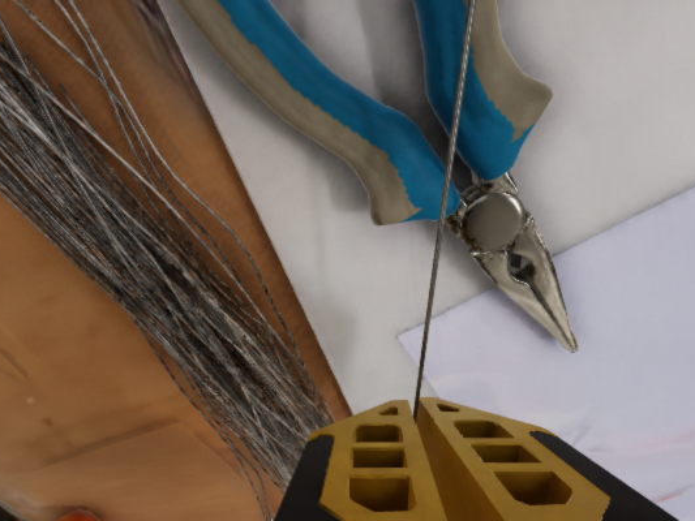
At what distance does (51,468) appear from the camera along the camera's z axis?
0.177m

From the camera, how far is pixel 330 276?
0.373ft

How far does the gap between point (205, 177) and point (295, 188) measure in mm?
28

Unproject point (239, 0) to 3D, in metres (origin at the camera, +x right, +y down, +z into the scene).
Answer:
(-0.020, -0.049, 0.066)

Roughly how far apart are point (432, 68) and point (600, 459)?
18.2cm

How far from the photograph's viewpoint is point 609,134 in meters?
0.091

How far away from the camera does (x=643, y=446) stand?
15.0 cm

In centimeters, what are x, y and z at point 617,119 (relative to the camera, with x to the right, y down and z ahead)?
(7.0, -3.7, 8.9)

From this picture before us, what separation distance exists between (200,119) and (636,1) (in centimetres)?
10.9

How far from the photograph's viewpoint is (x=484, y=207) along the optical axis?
0.089 meters

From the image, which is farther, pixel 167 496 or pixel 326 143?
pixel 167 496

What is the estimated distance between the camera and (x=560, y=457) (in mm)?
67

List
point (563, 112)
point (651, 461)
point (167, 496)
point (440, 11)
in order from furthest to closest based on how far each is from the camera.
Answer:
point (167, 496), point (651, 461), point (563, 112), point (440, 11)

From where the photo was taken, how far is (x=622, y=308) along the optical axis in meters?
0.116

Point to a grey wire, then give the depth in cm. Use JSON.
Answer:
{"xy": [454, 126], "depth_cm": 6.1}

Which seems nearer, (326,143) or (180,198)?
(326,143)

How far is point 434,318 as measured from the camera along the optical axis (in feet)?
0.392

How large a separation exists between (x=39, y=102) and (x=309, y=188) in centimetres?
6.9
